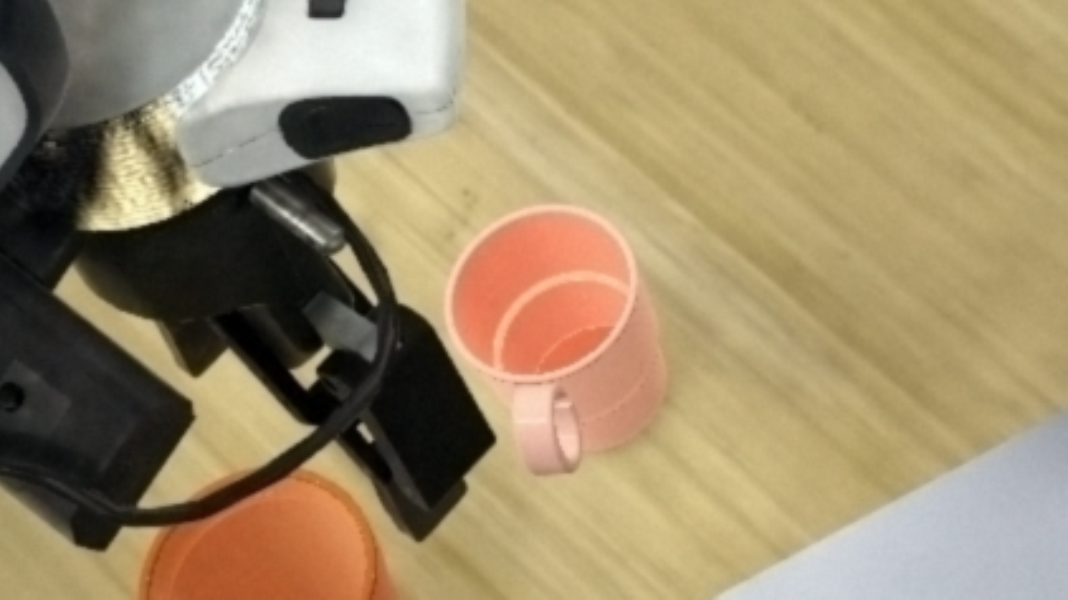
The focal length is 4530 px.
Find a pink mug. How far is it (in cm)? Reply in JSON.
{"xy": [603, 373], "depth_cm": 139.2}
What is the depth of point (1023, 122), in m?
1.455
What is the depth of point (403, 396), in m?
1.170
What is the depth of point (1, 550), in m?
1.491
